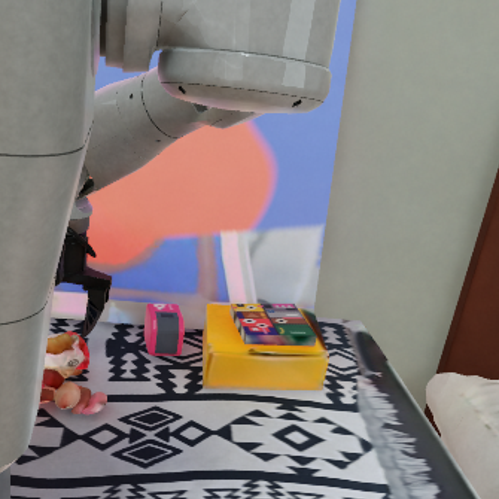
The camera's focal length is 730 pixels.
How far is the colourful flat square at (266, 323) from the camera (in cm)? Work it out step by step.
Physical span ≈ 11.4 cm
Endpoints: (235, 323), (309, 325)
Span in the image = √((309 - 235)² + (325 - 323)²) = 74 px
Distance from the camera = focal length · physical span / span in the image = 730 · 11.4 / 74 = 112.5 cm
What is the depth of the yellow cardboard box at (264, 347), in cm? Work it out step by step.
Physical span ≈ 18.8 cm
Endpoints: (202, 347), (326, 347)
Span in the image = 326 - 202 = 124 px
Distance from the camera = focal length · physical span / span in the image = 730 · 18.8 / 124 = 110.7 cm
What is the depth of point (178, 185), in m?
1.182
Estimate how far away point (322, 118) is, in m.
1.178
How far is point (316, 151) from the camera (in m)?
1.188
